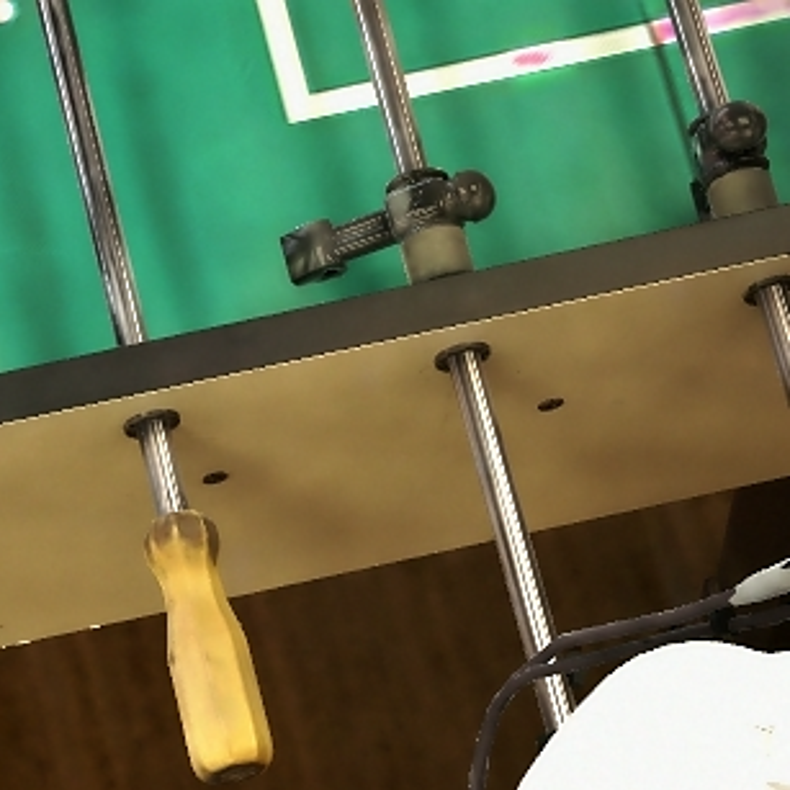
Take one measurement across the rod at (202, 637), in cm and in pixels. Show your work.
Physical span: about 18.0 cm
Edges: (148, 419), (239, 781)
Span in the image = sqrt((239 - 148)^2 + (781 - 419)^2) = 373 px
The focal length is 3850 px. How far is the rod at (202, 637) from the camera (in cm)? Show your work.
Depth = focal length * physical span / span in the image = 3850 * 18.0 / 373 = 185.8 cm
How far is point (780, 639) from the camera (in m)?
2.392
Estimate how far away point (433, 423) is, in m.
1.875
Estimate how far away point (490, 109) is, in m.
1.935
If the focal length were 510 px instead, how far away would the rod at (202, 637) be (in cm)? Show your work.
Depth = focal length * physical span / span in the image = 510 * 18.0 / 373 = 24.6 cm
